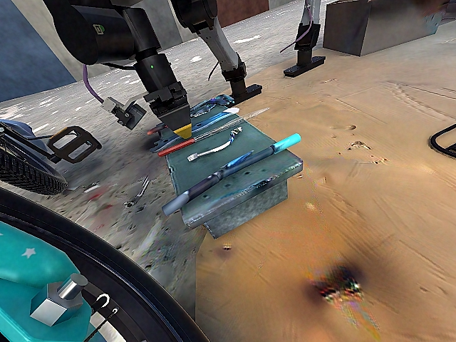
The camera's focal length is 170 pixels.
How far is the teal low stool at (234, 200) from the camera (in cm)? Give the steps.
Actual size ≈ 18.7 cm
Endpoints: (187, 227), (303, 161)
Apparent size = √((303 - 187)² + (227 - 161)²) = 133 px
Distance from the camera = focal length · actual size / apparent size = 170 · 18.7 / 133 = 23.9 cm
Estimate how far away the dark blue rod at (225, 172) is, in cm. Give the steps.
Actual size ≈ 23.1 cm
Endpoints: (162, 209), (296, 133)
Apparent size = √((296 - 162)² + (209 - 133)²) = 154 px
Distance from the camera = focal length · actual size / apparent size = 170 · 23.1 / 154 = 25.5 cm
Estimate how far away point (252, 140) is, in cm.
31.5
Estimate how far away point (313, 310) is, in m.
0.210
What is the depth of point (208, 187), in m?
0.247
